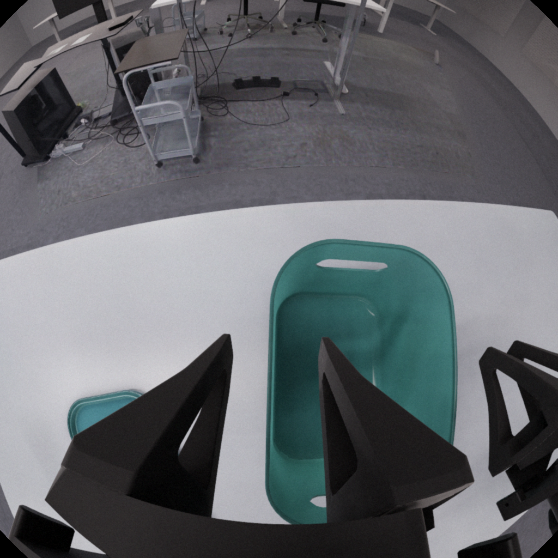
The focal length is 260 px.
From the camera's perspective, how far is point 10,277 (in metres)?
0.310

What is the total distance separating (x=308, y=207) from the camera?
38.6cm

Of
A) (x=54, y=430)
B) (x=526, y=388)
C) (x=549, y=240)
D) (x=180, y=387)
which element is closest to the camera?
(x=180, y=387)

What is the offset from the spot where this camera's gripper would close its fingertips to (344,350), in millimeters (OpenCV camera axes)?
(87, 66, 218)

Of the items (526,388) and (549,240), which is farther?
(549,240)

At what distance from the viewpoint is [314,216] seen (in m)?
0.383

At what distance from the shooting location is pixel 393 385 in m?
0.279

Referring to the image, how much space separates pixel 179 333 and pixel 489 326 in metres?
0.515

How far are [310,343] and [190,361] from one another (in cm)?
15.7

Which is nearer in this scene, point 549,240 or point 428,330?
point 428,330

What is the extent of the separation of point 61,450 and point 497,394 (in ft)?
1.769

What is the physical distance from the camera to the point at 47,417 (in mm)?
254

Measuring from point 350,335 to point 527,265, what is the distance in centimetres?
50.3

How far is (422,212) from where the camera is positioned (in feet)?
1.332

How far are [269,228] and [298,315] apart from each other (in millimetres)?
132

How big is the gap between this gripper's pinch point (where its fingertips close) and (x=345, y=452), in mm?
53

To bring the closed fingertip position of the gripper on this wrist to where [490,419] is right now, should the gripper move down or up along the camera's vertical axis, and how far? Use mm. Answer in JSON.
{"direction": "down", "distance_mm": 57}

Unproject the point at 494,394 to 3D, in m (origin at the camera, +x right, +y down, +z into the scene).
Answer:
(0.132, 0.071, 0.108)

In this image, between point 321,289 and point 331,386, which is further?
point 321,289

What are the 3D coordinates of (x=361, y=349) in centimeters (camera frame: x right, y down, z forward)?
(11.0, 9.5, 32.8)

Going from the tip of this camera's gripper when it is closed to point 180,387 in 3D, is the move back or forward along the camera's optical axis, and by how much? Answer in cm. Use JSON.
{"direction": "back", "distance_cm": 4.6}

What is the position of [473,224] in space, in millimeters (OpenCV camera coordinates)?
(394, -110, 413)

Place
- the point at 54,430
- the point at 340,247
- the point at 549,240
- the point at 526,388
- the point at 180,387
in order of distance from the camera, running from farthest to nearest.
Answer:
1. the point at 549,240
2. the point at 54,430
3. the point at 340,247
4. the point at 526,388
5. the point at 180,387

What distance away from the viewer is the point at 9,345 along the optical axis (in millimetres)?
275

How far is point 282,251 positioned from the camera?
1.187 feet

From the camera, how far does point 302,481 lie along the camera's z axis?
22.1 centimetres

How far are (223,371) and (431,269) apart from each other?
21.0 centimetres
